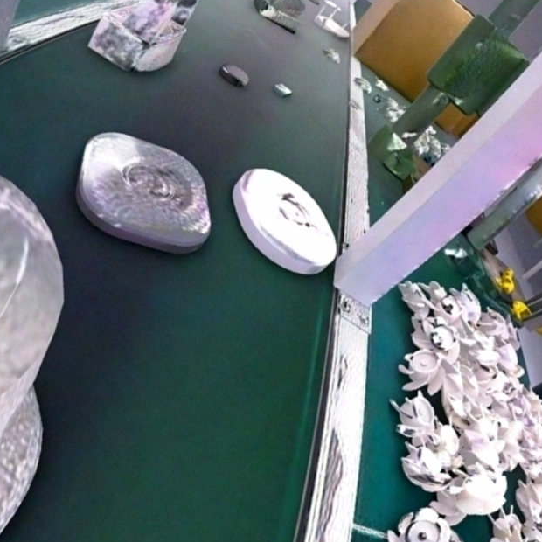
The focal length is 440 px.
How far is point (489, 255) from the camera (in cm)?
63.7
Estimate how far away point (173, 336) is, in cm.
28.0
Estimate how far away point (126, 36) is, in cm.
44.2
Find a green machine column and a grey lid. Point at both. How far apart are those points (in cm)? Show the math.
Green machine column: pixel (475, 54), depth ≈ 55.4 cm
Grey lid: pixel (127, 177), depth ≈ 33.1 cm
Gap across the image ≈ 50.7 cm
Depth gap = 55.4 − 33.1 = 22.3 cm
Total distance = √(gap across the image² + depth gap²) = √(50.7² + 22.3²) = 55.4 cm
